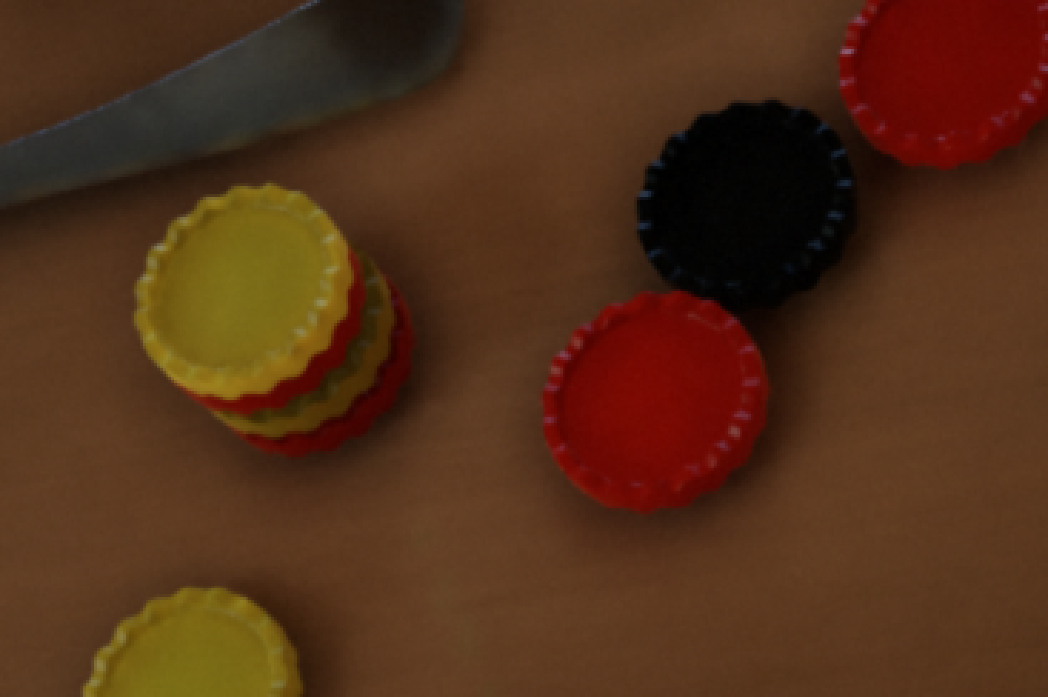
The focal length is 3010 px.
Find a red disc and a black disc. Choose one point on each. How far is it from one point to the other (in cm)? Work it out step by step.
Red disc: at (675, 412), depth: about 41.9 cm
Black disc: at (789, 198), depth: about 42.8 cm
Difference across the image: about 3.5 cm
Depth difference = 42.8 - 41.9 = 0.9 cm
Straight-line distance = sqrt(difference across the image^2 + depth difference^2) = sqrt(3.5^2 + 0.9^2) = 3.6 cm
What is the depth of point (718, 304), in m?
0.422
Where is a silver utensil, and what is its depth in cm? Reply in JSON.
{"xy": [378, 47], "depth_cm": 46.8}
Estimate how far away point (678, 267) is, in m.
0.429
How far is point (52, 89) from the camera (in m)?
0.493
